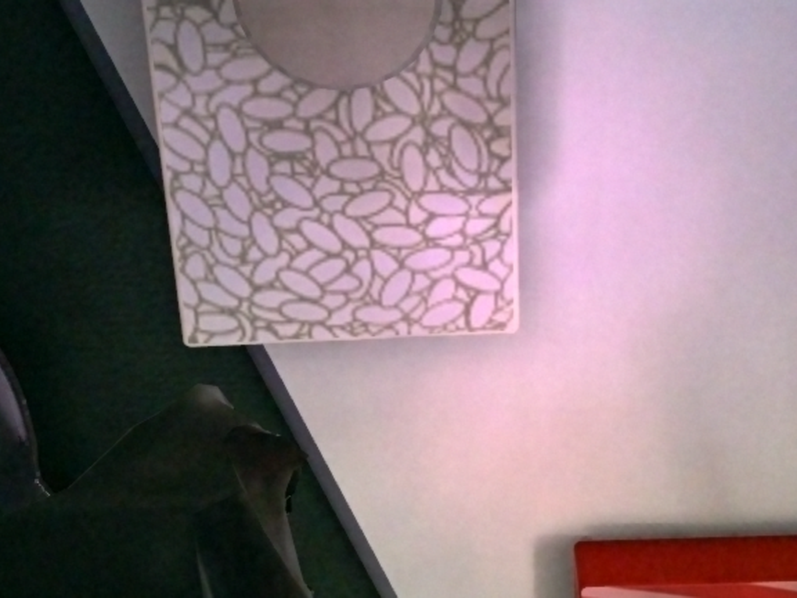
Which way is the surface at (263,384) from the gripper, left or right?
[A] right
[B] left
[B]
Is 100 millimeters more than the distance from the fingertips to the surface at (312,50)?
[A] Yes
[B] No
[A]
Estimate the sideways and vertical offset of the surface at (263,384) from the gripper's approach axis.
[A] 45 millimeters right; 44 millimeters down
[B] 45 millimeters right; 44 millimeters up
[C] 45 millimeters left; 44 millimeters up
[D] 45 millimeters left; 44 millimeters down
[D]
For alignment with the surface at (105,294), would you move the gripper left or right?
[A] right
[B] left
[B]
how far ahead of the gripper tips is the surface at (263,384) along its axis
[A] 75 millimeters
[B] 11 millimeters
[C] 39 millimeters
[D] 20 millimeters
[A]
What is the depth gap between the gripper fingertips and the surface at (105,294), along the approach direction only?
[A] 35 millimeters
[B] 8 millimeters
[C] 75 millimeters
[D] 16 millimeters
[C]
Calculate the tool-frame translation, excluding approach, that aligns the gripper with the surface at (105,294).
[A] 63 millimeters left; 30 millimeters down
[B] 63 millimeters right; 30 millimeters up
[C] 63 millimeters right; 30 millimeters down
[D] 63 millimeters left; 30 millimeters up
[A]
